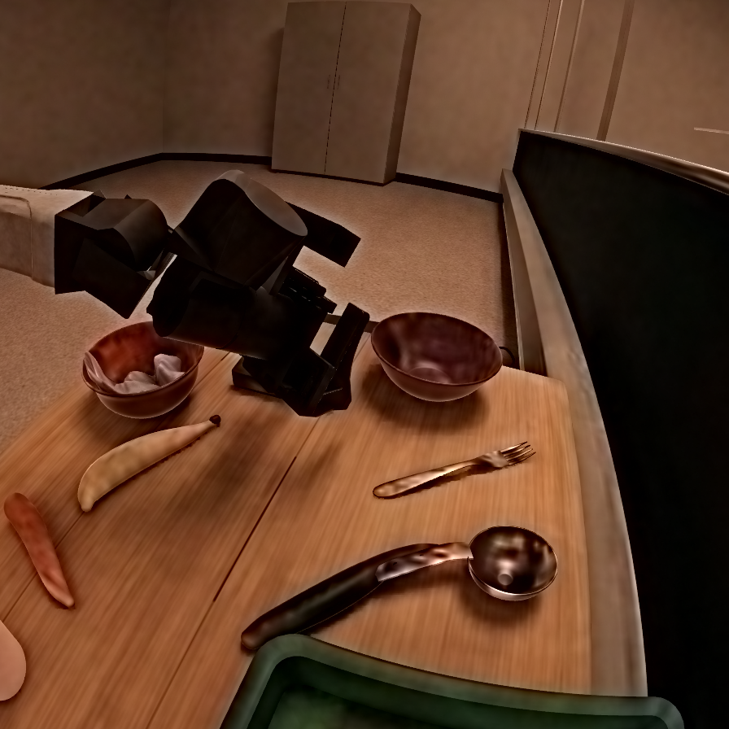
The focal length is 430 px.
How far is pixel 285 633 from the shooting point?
0.253 meters

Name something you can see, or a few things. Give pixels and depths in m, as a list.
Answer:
- curved pale yellow rod (143, 451): 0.370 m
- metal utensil (490, 460): 0.424 m
- orange carrot (37, 531): 0.270 m
- purple bowl (445, 347): 0.565 m

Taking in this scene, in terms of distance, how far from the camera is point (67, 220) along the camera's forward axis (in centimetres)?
21.2

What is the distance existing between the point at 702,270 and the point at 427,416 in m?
0.398

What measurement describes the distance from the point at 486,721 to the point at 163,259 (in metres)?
0.355

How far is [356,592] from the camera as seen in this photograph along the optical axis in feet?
0.924

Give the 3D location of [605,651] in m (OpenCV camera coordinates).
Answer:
(0.248, 0.306, 0.325)

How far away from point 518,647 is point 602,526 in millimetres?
280

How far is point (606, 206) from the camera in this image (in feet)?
2.689

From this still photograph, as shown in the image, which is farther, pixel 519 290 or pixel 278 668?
pixel 519 290

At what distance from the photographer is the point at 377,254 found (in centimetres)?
220.2

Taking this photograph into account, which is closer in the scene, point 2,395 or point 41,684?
point 41,684

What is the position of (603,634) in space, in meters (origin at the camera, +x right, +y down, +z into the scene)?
(0.251, 0.294, 0.343)

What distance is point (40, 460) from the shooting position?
0.359 meters

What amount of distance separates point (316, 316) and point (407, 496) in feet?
0.614

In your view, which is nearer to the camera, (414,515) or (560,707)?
(560,707)

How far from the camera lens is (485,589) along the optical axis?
0.917 ft

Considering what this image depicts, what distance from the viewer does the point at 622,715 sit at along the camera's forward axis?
165 mm
